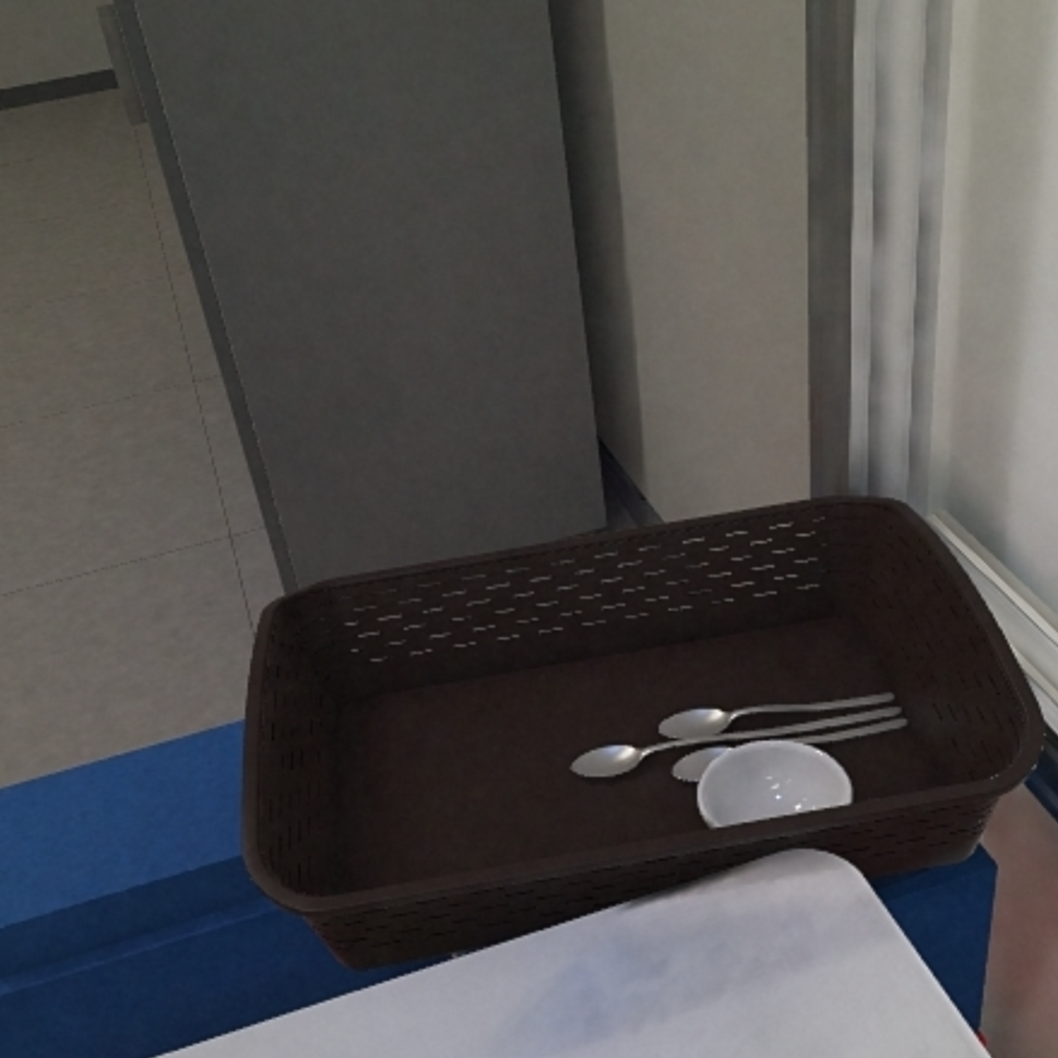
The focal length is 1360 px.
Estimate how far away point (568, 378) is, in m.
1.750
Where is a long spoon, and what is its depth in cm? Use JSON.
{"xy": [599, 763], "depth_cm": 81.9}
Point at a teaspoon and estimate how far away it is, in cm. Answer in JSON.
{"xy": [681, 724], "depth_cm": 83.9}
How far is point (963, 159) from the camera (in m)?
0.842
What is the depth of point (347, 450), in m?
1.707
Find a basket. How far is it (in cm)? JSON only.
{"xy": [414, 780], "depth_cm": 82.8}
